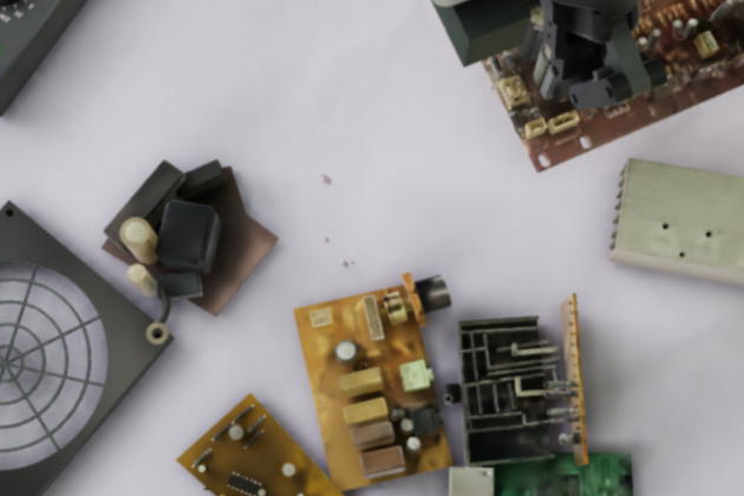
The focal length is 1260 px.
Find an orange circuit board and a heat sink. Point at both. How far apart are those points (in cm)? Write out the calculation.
Orange circuit board: at (376, 404), depth ≈ 65.1 cm
Heat sink: at (722, 210), depth ≈ 67.4 cm
Difference across the image ≈ 21.2 cm
Depth difference = 67.4 − 65.1 = 2.3 cm
Total distance = √(difference across the image² + depth difference²) = √(21.2² + 2.3²) = 21.3 cm
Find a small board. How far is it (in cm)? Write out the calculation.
Location: (200, 217)
Edges: (142, 183), (225, 306)
Size in pixels = √((225 − 142)² + (306 − 183)²) = 148 px
Physical size ≈ 8.2 cm
Distance = focal length × physical size ÷ size in pixels = 1260 × 8.2 ÷ 148 = 69.8 cm
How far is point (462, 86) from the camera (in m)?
0.73
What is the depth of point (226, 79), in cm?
73.8
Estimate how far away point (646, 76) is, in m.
0.53
